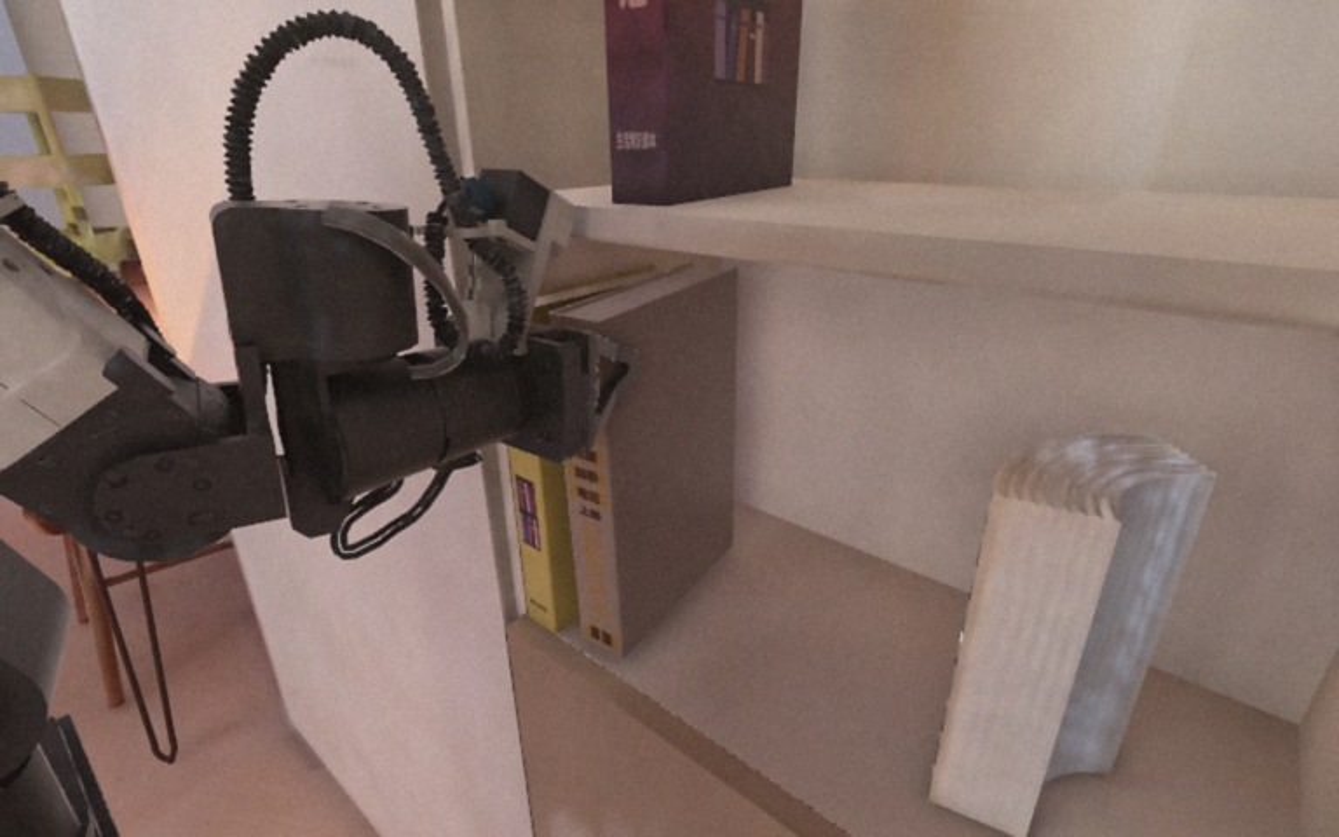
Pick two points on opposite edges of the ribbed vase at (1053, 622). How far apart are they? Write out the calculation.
Physical size ≈ 24.0 cm
Opposite edges: (981, 822), (1122, 432)
Apparent size = sqrt((1122 - 981)^2 + (822 - 432)^2) = 415 px
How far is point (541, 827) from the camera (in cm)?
64.1
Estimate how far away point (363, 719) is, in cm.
98.5
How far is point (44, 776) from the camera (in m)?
0.274
